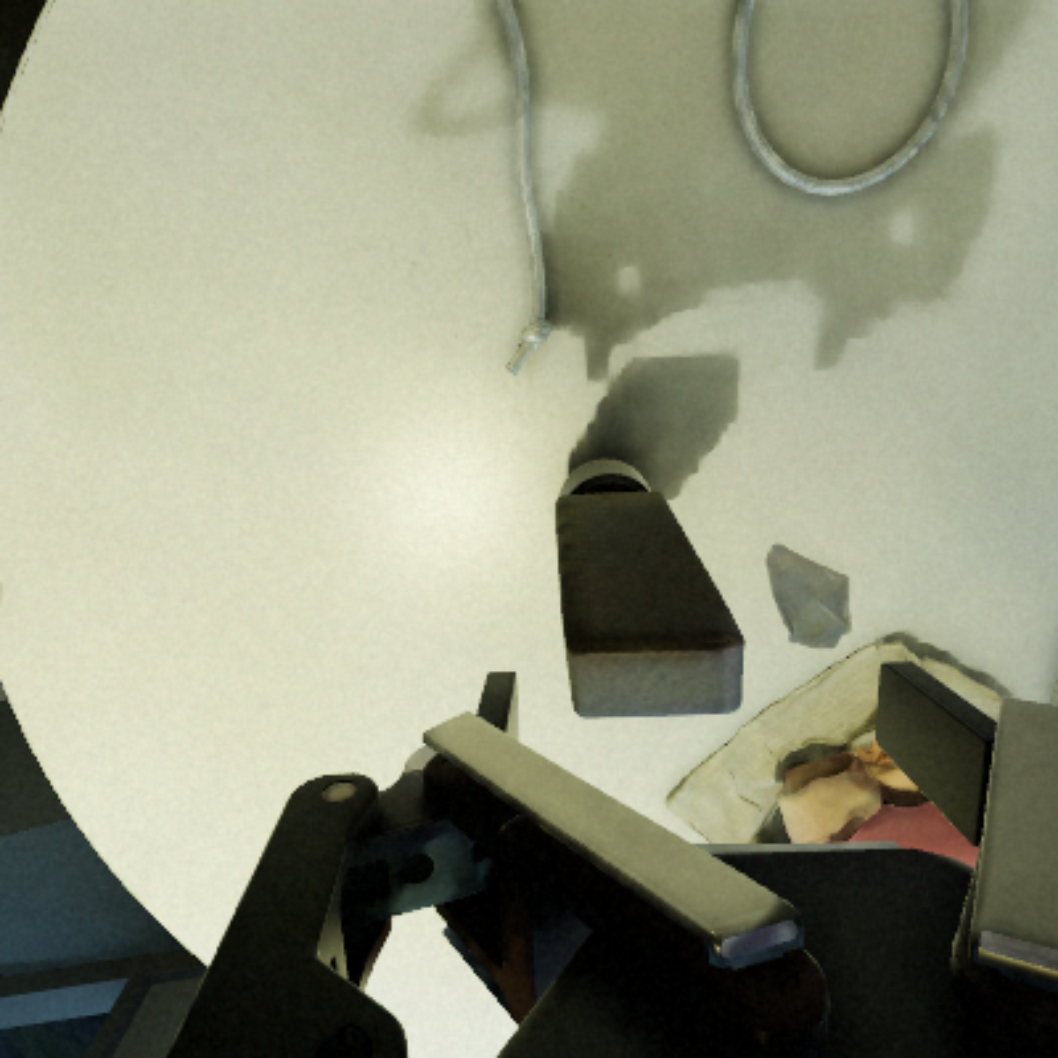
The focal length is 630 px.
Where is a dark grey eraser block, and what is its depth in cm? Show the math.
Pixel: (628, 630)
Edges: (560, 609), (724, 599)
Apparent size = √((724 − 560)² + (609 − 599)²) = 164 px
Real size ≈ 4.8 cm
Distance from the camera = focal length × real size / apparent size = 630 × 4.8 / 164 = 18.4 cm
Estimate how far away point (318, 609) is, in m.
0.335
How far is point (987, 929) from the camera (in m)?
0.062
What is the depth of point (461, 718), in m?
0.107
